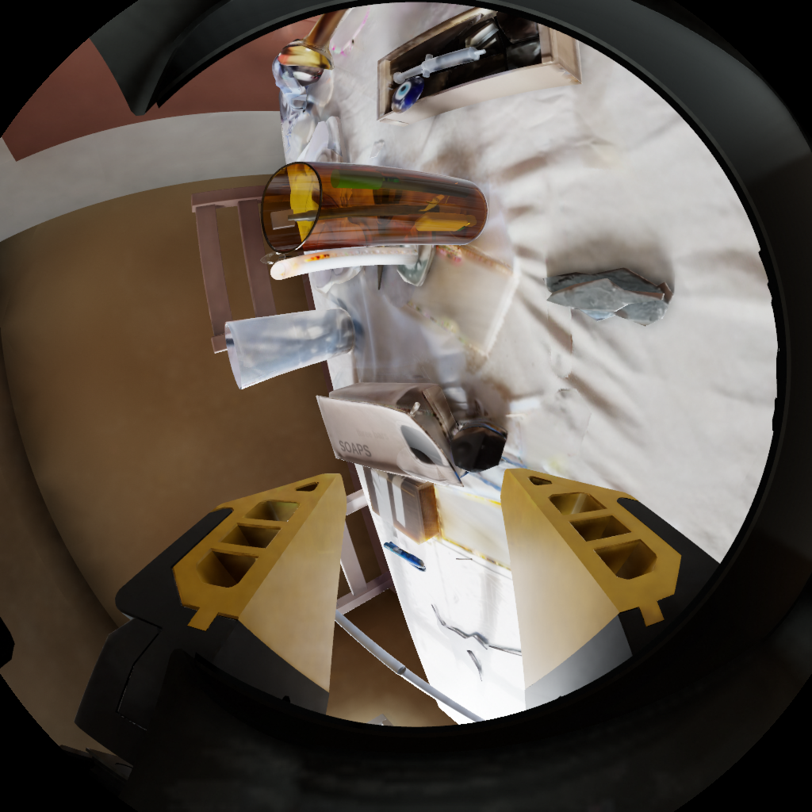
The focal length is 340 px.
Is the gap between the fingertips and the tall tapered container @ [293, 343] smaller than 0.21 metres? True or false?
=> False
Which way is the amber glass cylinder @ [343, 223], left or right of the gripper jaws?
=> left
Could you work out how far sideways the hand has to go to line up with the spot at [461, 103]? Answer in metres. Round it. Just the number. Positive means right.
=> 0.04
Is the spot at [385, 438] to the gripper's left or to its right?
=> left
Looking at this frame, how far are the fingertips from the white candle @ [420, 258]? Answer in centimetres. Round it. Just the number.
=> 32
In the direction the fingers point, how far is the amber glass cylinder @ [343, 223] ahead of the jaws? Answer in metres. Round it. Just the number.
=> 0.16
